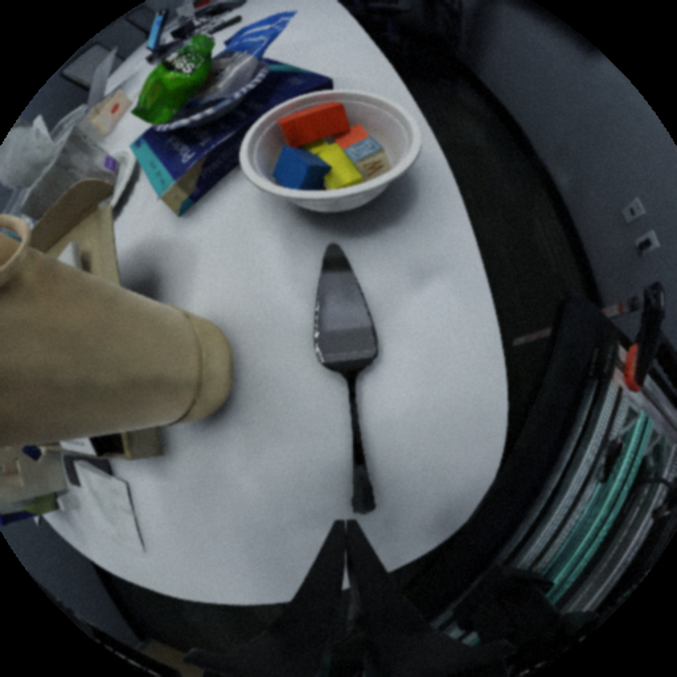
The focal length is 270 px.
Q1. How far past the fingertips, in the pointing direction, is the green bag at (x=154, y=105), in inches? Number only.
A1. 6.1

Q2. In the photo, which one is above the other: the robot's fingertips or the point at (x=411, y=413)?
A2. the point at (x=411, y=413)

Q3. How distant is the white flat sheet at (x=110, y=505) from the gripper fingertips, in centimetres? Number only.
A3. 32.9

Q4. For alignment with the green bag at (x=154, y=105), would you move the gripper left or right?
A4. left

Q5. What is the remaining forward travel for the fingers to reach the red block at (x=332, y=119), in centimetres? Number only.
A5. 15.7

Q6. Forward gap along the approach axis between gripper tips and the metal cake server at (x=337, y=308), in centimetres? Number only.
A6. 13.3

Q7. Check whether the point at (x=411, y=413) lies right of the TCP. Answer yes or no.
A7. yes

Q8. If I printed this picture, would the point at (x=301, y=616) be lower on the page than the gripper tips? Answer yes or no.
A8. yes

